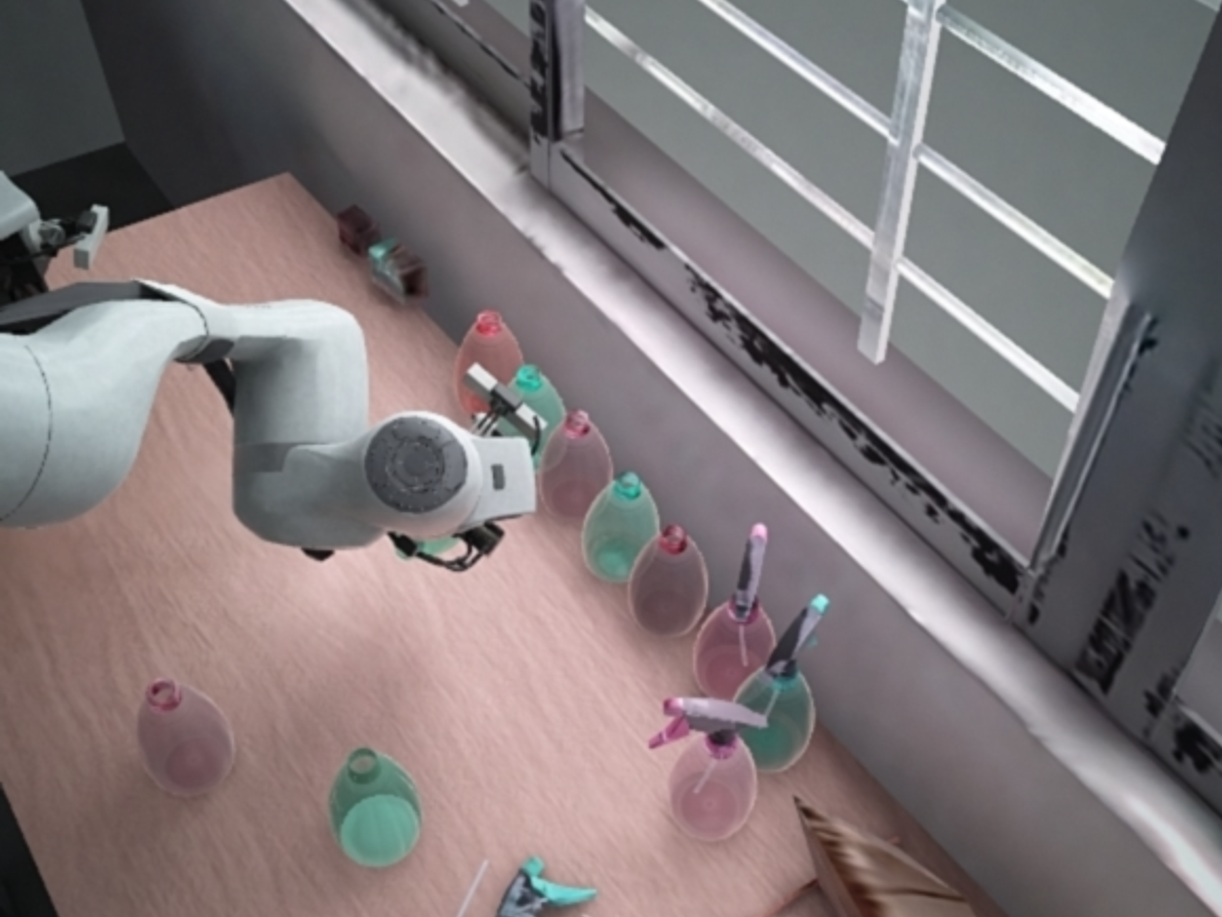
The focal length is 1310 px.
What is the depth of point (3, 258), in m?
1.192
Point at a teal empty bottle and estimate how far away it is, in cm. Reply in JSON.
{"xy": [363, 823], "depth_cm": 113.0}
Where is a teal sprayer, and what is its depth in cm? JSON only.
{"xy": [523, 888], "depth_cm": 117.6}
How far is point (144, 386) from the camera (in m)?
0.780
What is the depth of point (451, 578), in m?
1.404
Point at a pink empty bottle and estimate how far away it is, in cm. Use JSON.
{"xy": [563, 496], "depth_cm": 141.8}
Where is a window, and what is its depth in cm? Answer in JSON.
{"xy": [1191, 306], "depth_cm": 82.1}
